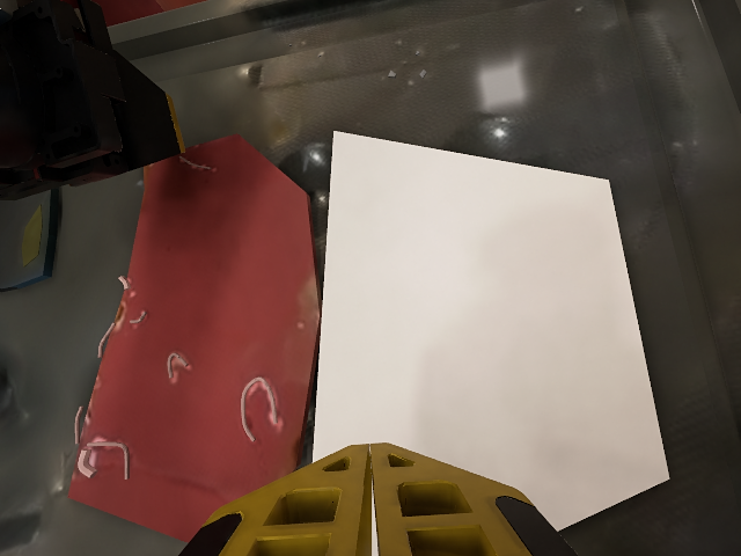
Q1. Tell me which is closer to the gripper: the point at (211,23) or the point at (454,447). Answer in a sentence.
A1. From the fingertips, the nearer of the point at (211,23) and the point at (454,447) is the point at (454,447).

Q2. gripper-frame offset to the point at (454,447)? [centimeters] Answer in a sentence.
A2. The gripper should go 4.2 cm right, 5.6 cm down and 6.2 cm forward.

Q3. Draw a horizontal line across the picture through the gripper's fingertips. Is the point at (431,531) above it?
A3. No.

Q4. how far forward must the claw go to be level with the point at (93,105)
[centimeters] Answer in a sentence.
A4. Along where the gripper points, the separation between its tips and the point at (93,105) is 8.4 cm.

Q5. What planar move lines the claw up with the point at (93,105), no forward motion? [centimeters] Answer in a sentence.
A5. The gripper is lined up with the point at (93,105) once it moves 11.1 cm left and 9.7 cm up.

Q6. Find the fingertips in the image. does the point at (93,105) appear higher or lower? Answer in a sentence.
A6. The point at (93,105) is higher in the image.

